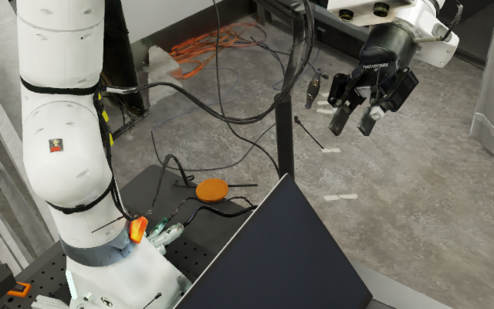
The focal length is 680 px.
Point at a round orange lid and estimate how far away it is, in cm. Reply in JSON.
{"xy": [211, 193], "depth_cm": 141.1}
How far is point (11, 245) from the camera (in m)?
1.65
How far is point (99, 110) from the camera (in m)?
1.02
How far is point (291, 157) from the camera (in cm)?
123.8
